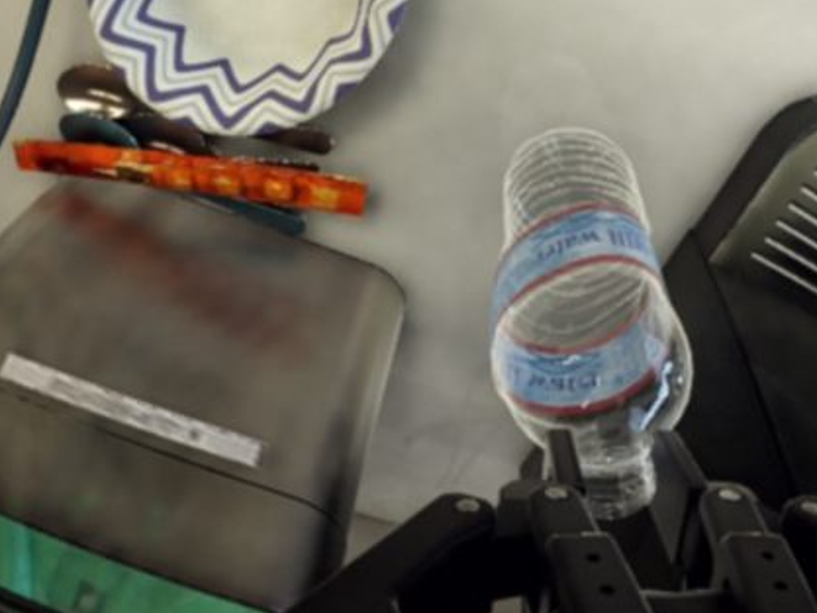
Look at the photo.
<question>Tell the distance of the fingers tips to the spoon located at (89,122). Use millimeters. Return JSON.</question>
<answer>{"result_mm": 310}</answer>
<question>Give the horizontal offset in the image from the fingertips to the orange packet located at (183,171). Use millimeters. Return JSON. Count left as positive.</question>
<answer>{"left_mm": 190}</answer>
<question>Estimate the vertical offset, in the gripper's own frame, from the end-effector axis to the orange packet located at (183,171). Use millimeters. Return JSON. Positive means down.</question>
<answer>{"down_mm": -88}</answer>
